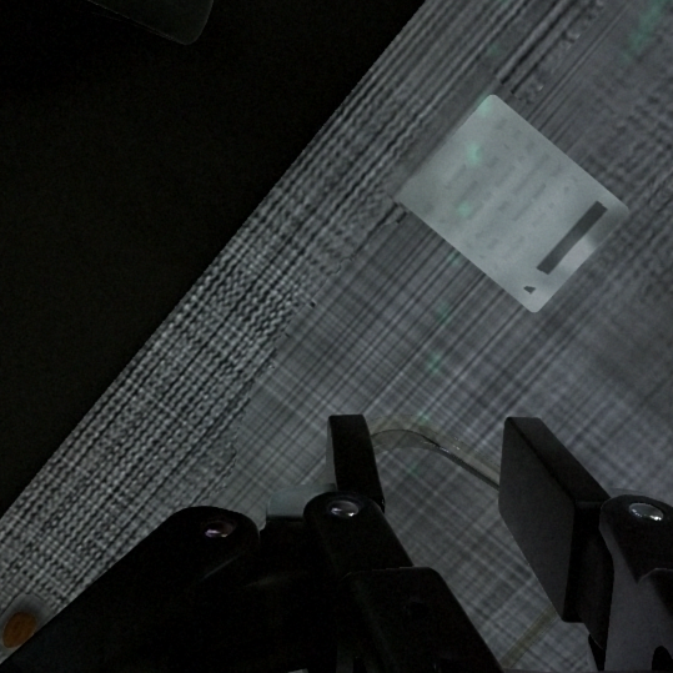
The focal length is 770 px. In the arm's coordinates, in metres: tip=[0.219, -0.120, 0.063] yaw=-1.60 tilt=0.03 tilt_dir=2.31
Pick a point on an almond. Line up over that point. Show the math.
Almond: pixel (16, 632)
Going straight down, the gripper lands at: (374, 319)
Gap right in the picture: about -0.128 m
Gap up in the picture: about -0.121 m
Picture right, in the arm's axes = (cos(yaw), sin(yaw)) = (cos(-1.60), sin(-1.60)) = (-0.029, -1.000)
Picture up, in the arm's axes = (-sin(yaw), cos(yaw)) = (1.000, -0.029)
Move = gap right * picture right + gap up * picture up = -0.128 * (-0.029, -1.000) + (-0.121) * (1.000, -0.029) = (-0.117, 0.132) m
Target = tip + move = (0.219, -0.120) + (-0.117, 0.132) = (0.102, 0.012) m
Distance to move = sqrt((-0.117)^2 + 0.132^2) = 0.176 m
Lined up to begin with (within 0.02 m)? 0.176 >= 0.02, so no
